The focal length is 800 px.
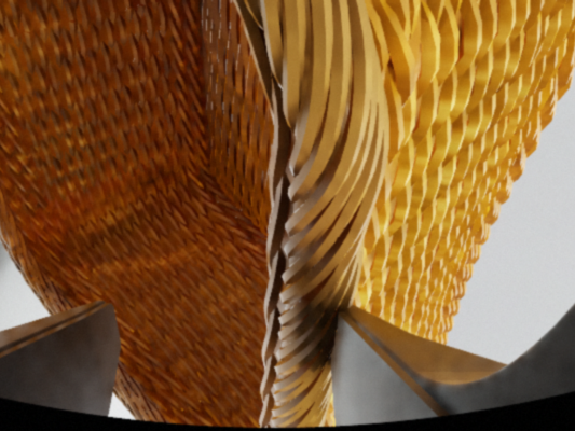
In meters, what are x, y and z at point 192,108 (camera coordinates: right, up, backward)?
(-0.040, 0.045, -0.333)

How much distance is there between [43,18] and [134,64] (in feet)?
0.138

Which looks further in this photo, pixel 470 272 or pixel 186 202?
pixel 186 202

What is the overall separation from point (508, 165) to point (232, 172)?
16.5 centimetres

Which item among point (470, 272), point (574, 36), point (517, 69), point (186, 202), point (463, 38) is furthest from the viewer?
point (186, 202)

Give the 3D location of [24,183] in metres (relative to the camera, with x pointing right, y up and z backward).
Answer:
(-0.109, 0.013, -0.328)

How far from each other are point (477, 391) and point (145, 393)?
0.302 metres

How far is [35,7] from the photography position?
26.7 cm

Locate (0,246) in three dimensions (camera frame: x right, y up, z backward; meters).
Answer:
(-0.134, -0.014, -0.368)

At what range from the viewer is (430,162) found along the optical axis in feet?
0.439

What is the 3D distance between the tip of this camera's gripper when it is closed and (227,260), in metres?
0.221

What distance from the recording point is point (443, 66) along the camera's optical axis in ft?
0.365

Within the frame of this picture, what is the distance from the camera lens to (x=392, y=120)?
108 mm

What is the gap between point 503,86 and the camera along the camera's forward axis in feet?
0.447

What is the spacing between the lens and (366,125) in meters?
0.089

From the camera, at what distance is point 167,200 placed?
36.7 centimetres

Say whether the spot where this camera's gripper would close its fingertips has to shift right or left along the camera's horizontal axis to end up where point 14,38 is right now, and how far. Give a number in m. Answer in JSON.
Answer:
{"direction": "left", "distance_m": 0.083}

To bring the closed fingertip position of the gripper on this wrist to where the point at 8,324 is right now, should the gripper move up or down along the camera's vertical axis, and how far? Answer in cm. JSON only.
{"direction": "down", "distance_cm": 3.6}

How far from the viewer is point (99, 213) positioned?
0.364 meters

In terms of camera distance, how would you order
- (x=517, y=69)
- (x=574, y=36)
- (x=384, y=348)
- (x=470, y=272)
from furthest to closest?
1. (x=470, y=272)
2. (x=574, y=36)
3. (x=517, y=69)
4. (x=384, y=348)

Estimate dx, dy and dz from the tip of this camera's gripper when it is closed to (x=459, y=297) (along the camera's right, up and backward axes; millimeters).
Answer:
(68, -9, -129)

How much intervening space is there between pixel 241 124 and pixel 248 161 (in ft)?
0.059

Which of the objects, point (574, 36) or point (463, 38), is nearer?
point (463, 38)

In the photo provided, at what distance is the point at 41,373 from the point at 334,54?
0.052 metres

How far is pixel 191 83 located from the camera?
32.2cm

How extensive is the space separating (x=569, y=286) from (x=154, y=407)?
46.0 centimetres
